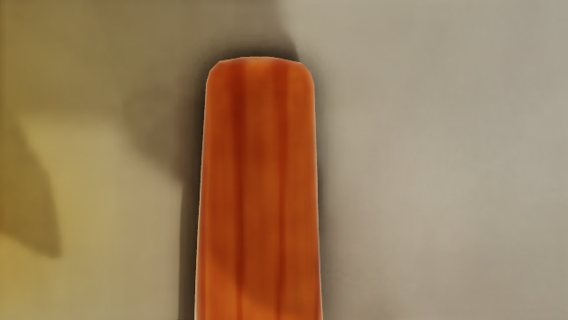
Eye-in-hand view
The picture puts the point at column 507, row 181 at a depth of 0.12 m.
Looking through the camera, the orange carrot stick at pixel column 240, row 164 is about 0.10 m away.
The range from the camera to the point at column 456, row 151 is 0.12 m.
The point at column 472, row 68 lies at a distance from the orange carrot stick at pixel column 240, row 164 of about 0.04 m.
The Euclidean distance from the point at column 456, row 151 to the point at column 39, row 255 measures 0.08 m.
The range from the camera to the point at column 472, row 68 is 0.11 m.
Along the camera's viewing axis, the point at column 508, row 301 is 0.12 m out.
